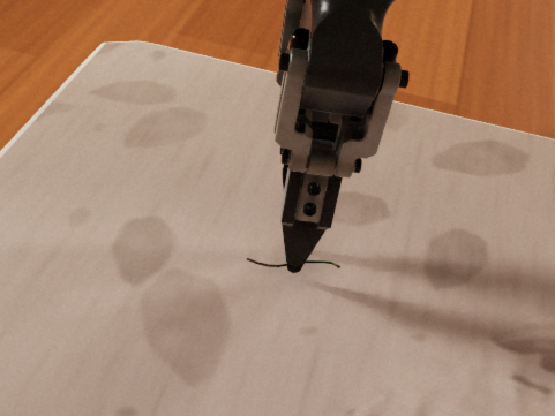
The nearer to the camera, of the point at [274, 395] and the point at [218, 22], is the point at [274, 395].
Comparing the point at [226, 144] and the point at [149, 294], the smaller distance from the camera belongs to the point at [149, 294].
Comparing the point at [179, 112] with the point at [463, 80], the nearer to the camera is the point at [179, 112].
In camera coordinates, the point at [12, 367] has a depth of 0.336 m.
